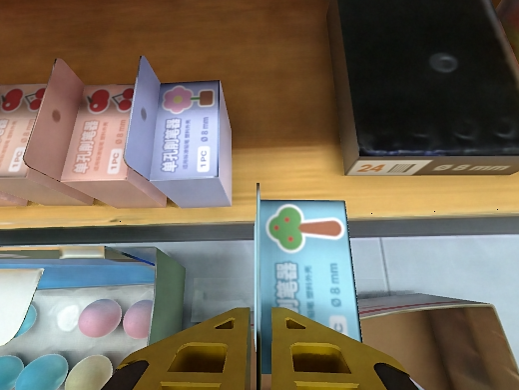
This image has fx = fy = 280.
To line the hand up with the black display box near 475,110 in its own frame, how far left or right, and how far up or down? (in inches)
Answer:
Right by 4.9 inches, then up by 2.0 inches.
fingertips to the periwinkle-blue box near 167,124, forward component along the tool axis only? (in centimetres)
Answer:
7.2 centimetres.
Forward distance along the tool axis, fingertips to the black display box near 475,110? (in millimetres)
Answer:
105 millimetres.
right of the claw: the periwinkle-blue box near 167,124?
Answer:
Nope.
